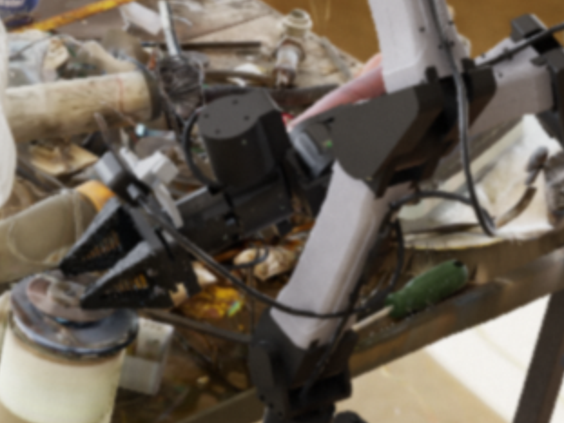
Relative to the camera, the green handled screwdriver at pixel x=434, y=280 sits at a depth of 3.00 m.
The range from the camera to pixel x=91, y=289 is 2.60 m.
The camera is separated from pixel x=155, y=356 by 2.75 m.
